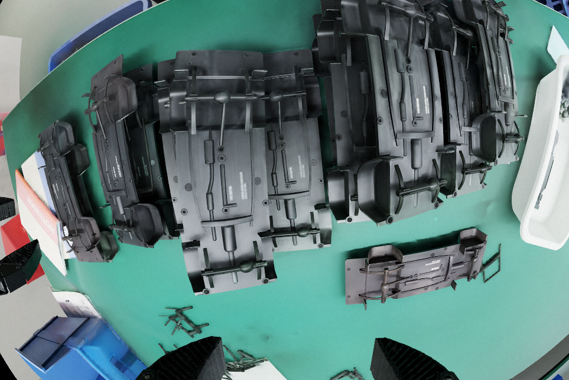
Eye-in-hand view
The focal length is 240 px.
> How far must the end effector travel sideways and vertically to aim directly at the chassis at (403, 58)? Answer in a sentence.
Translate 2.9 in to the right and 7.4 in up.
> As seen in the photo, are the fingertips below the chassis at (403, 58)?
Yes.
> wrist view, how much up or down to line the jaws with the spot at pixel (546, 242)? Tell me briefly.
Estimate: 0.5 in up.
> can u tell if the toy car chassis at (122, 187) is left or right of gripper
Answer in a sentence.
The answer is left.
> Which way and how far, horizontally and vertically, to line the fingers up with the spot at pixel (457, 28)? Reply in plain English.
5.4 in to the right and 9.2 in up, then it's aligned.
